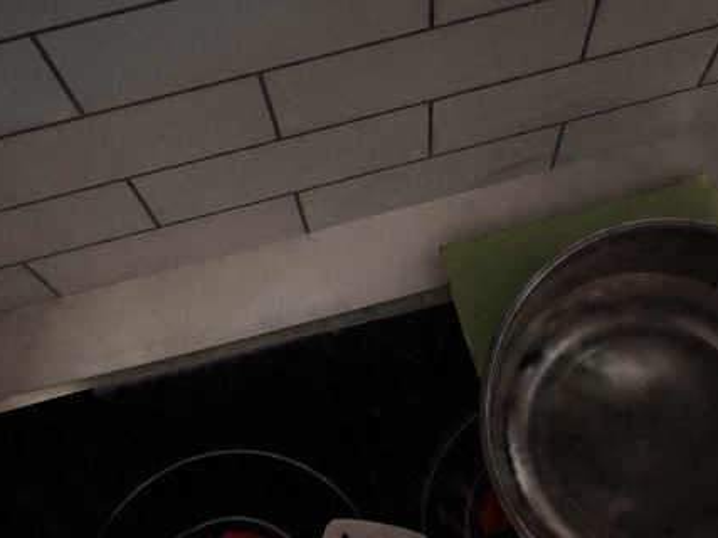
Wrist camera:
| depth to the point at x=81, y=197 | 11 inches. |
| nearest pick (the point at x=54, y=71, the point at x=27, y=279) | The point at x=54, y=71. |
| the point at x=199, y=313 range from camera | 14 inches. |
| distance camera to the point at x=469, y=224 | 14 inches. |
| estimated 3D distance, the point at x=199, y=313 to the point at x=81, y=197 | 3 inches. |
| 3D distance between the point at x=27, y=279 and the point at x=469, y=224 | 7 inches. |
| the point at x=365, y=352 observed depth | 13 inches. |
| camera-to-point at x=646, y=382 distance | 12 inches. |
